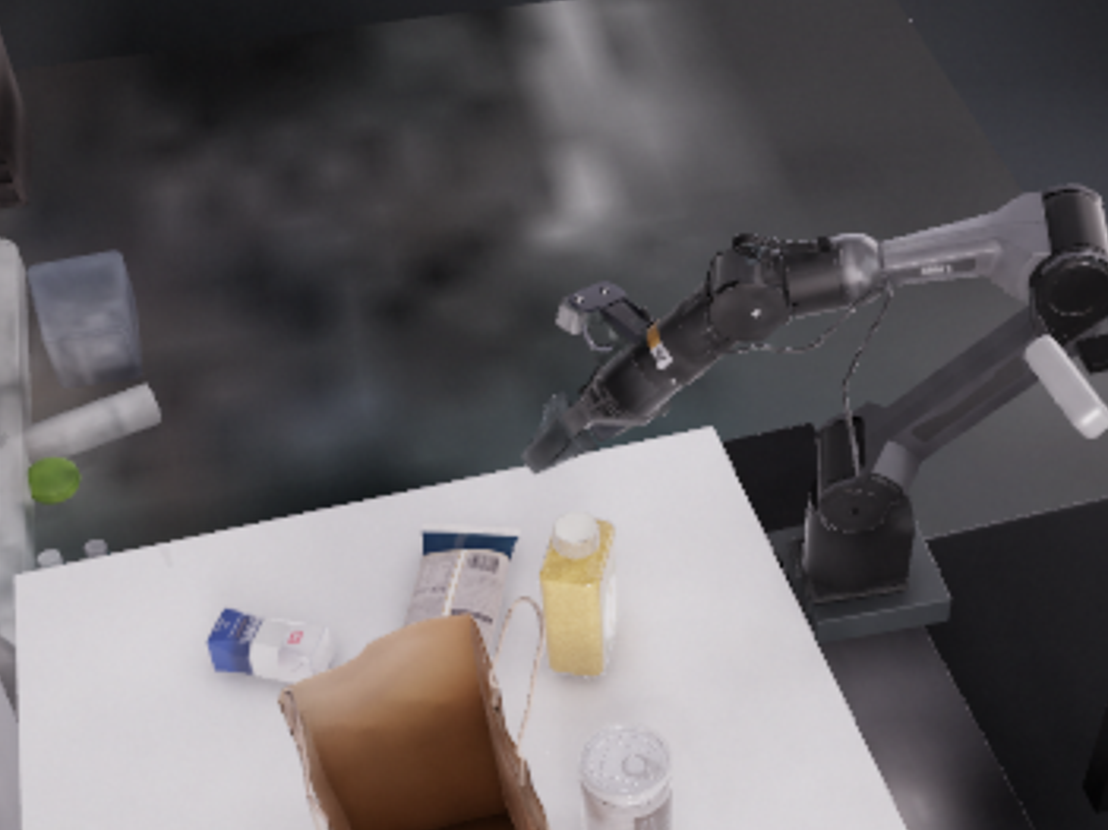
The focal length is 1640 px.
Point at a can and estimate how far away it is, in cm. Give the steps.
Location: (639, 755)
Endpoints: (578, 763), (672, 763)
Size in pixels = 672 - 578 = 94 px
Physical size ≈ 7.2 cm
Distance = focal length · physical size / size in pixels = 1640 · 7.2 / 94 = 125.6 cm
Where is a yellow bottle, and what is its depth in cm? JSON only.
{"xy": [576, 598], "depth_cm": 138.9}
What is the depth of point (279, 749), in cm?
142.5
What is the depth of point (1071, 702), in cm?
150.7
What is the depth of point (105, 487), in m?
2.68
